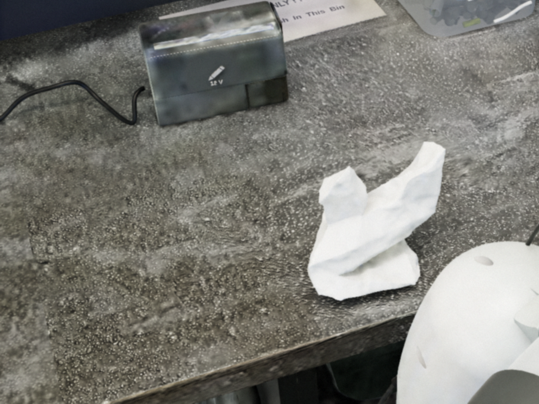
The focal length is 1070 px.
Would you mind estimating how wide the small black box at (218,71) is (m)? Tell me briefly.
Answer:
Just about 0.16 m.
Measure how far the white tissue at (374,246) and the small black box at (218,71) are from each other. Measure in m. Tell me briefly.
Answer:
Roughly 0.32 m.
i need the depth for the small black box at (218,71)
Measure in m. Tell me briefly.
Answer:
1.20 m or so.
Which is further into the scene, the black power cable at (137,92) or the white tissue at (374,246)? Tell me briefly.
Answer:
The black power cable, by depth.
